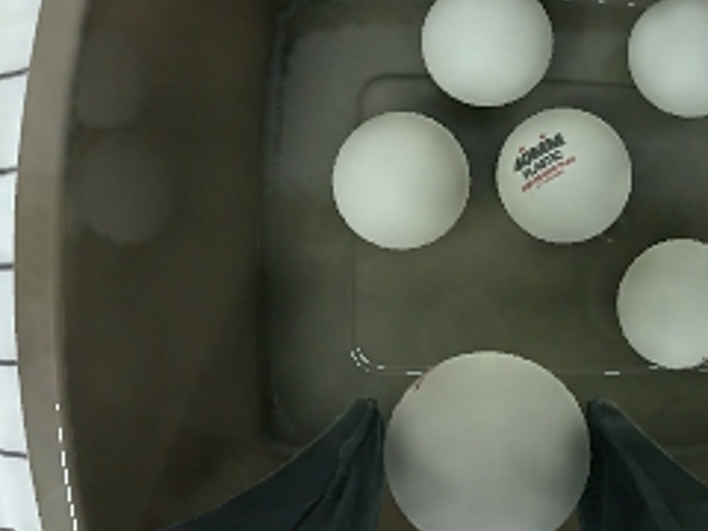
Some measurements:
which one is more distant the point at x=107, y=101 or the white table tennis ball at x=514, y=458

the point at x=107, y=101

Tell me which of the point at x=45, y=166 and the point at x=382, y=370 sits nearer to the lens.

the point at x=45, y=166

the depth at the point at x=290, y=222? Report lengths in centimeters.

roughly 21 cm

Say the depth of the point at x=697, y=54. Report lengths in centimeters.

roughly 15 cm

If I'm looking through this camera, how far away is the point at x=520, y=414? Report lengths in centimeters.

roughly 10 cm

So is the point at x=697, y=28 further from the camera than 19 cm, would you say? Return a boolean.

false

